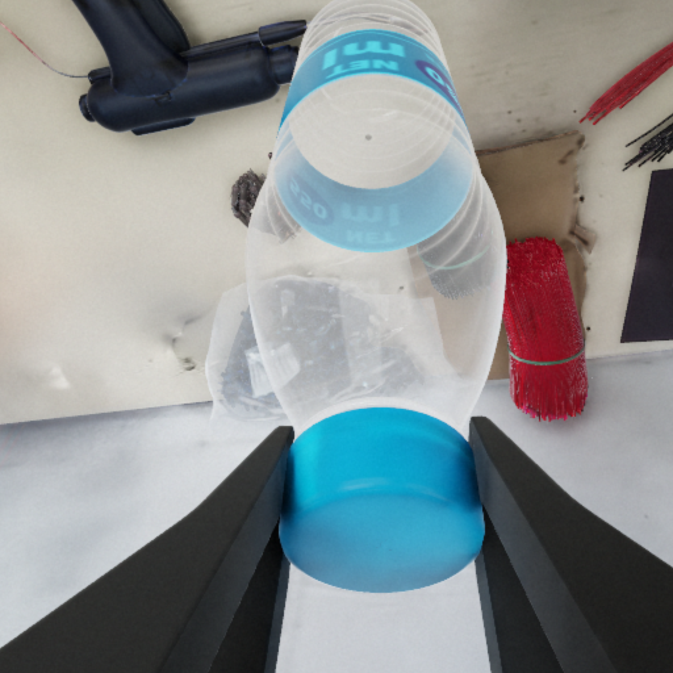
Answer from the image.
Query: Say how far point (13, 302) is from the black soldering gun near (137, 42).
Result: 0.249 m
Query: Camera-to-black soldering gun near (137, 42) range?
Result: 0.303 m
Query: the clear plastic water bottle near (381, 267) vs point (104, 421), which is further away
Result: point (104, 421)
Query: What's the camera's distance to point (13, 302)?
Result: 0.471 m
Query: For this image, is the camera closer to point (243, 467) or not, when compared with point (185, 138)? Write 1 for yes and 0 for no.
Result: 1
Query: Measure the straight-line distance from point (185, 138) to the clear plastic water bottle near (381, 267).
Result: 0.293 m
